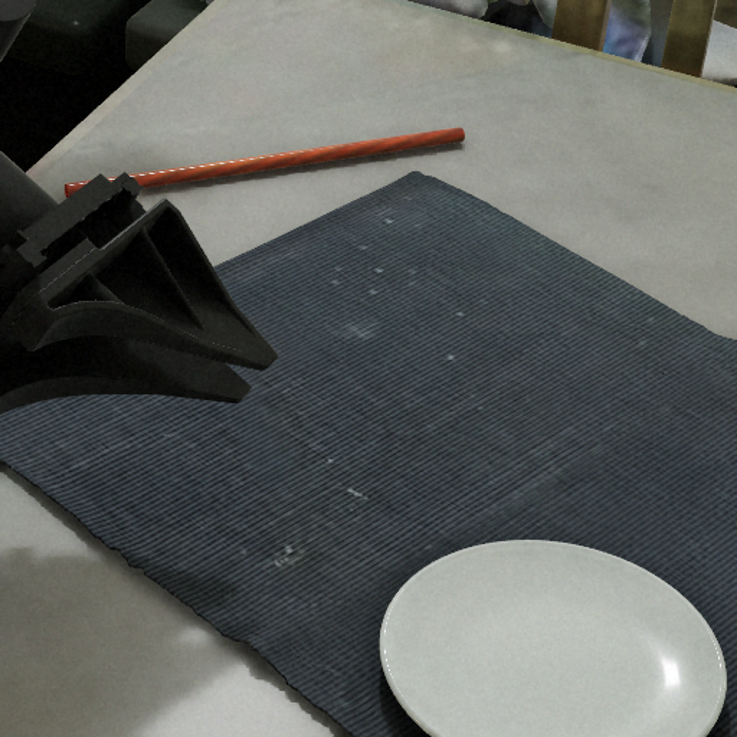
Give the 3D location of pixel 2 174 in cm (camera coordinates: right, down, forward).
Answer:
(-14.5, -7.7, 87.9)

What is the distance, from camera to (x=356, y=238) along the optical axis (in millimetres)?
1150

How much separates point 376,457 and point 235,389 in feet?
0.320

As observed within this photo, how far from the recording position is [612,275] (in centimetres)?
114.1

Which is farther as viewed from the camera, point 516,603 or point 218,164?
point 218,164

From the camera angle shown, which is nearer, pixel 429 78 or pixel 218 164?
pixel 218 164

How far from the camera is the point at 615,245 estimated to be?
3.840ft

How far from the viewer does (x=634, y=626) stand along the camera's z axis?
91.9 cm

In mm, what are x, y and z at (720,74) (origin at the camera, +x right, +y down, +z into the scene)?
(303, -254, 1913)

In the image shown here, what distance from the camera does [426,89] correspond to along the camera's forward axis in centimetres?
128.9

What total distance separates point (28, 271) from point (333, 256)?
31.6cm

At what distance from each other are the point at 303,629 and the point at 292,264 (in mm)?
272

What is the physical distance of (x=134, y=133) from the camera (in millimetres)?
1223

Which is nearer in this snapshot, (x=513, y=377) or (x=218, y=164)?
(x=513, y=377)

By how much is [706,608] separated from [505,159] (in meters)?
0.371

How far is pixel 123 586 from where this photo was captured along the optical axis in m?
0.925

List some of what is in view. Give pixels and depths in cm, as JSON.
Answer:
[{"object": "red straw", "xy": [189, 174], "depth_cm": 118.0}]

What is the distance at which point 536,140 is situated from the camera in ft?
4.110
